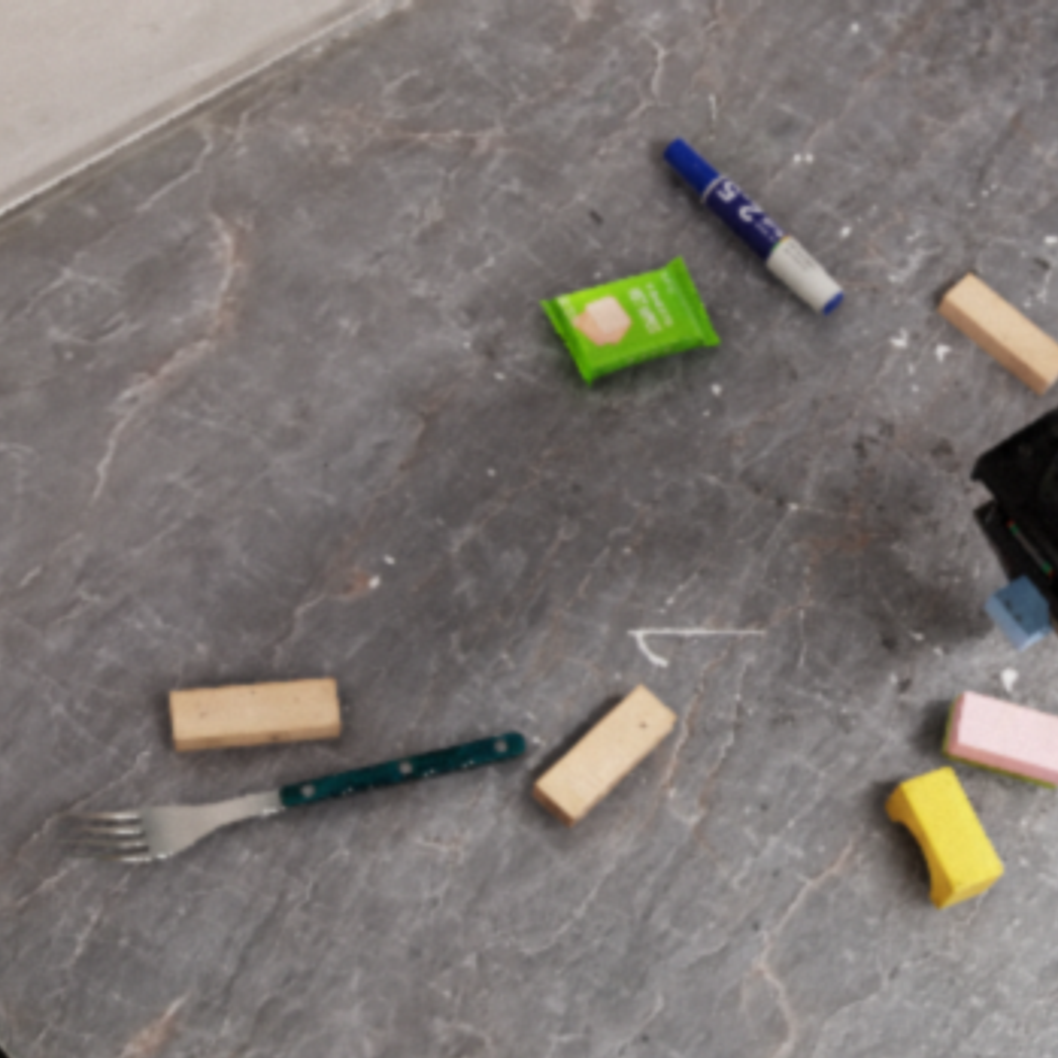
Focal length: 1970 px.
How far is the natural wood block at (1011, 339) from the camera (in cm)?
110.1
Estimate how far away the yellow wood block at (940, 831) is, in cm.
94.7
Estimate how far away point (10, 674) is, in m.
0.91
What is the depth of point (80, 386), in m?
0.97
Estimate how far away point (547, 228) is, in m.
1.07
